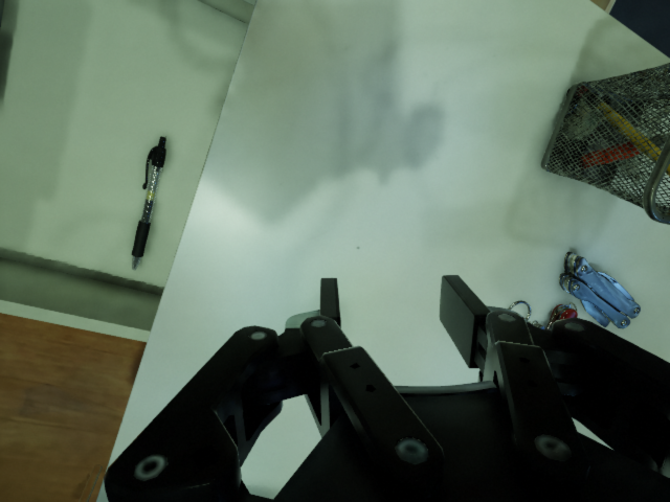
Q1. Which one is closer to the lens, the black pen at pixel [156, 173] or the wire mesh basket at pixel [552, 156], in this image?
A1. The wire mesh basket.

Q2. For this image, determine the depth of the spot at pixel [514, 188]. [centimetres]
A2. 32.0 cm.

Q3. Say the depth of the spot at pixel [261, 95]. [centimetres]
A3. 25.8 cm.

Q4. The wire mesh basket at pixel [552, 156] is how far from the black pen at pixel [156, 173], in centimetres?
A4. 35.9 cm.

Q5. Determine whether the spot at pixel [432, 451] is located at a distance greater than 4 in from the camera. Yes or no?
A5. No.

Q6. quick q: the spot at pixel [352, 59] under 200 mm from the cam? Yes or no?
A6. No.

